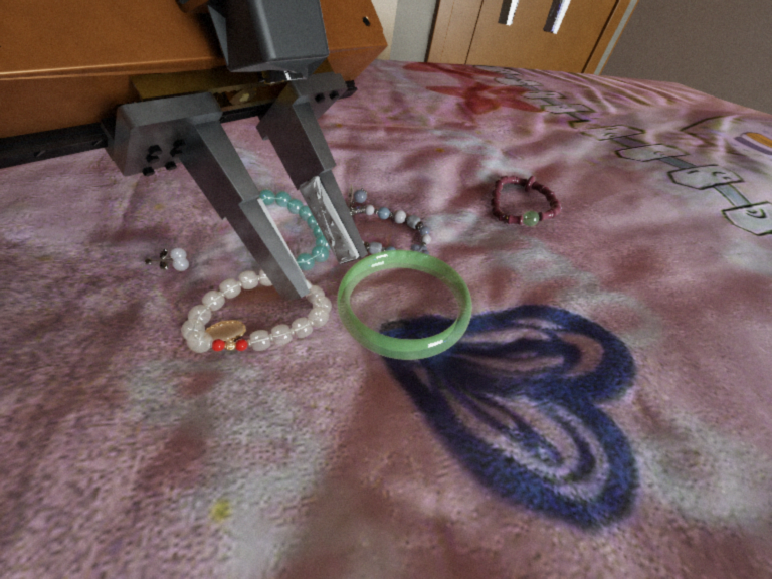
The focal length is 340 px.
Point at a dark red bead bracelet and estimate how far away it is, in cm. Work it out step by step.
Position in the image: (556, 209)
Edges: (491, 199), (559, 202)
Span in pixels = sqrt((559 - 491)^2 + (202 - 199)^2) = 68 px
Real span ≈ 5.3 cm
Distance = focal length * real span / span in pixels = 340 * 5.3 / 68 = 26.5 cm
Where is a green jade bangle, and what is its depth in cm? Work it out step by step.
Position in the image: (455, 279)
Edges: (337, 305), (472, 305)
Span in pixels = 472 - 337 = 135 px
Real span ≈ 7.3 cm
Distance = focal length * real span / span in pixels = 340 * 7.3 / 135 = 18.4 cm
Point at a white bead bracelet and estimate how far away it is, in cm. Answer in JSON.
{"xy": [219, 331], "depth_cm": 16.3}
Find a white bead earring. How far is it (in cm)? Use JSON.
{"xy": [178, 254], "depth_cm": 19.2}
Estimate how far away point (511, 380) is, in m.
0.162
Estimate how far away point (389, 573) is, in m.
0.102
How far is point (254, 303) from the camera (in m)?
0.186
